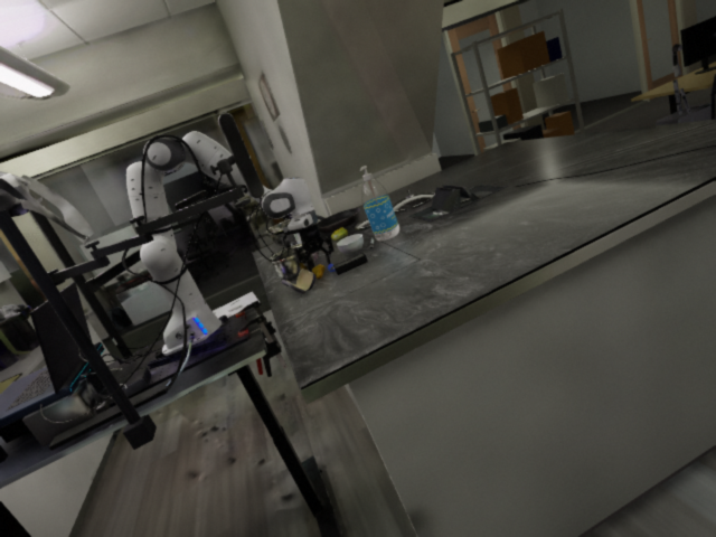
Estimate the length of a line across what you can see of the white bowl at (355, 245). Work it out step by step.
True size ≈ 11.0 cm
Edges: (339, 250), (363, 238)
Size in the image = √((363 − 339)² + (250 − 238)²) = 27 px
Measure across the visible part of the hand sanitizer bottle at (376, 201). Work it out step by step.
True size ≈ 24.9 cm
Edges: (368, 180), (390, 239)
Size in the image = √((390 − 368)² + (239 − 180)²) = 63 px
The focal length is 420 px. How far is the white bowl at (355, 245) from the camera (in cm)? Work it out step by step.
Depth = focal length × true size / size in the image = 420 × 11.0 / 27 = 171.1 cm
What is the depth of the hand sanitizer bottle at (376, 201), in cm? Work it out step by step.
Depth = focal length × true size / size in the image = 420 × 24.9 / 63 = 166.0 cm
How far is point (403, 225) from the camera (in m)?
1.835
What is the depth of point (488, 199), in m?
1.728
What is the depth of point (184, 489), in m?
2.420
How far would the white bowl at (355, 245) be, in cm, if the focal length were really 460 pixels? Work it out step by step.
Depth = focal length × true size / size in the image = 460 × 11.0 / 27 = 187.4 cm
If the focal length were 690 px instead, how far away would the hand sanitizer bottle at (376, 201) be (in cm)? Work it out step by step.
Depth = focal length × true size / size in the image = 690 × 24.9 / 63 = 272.7 cm
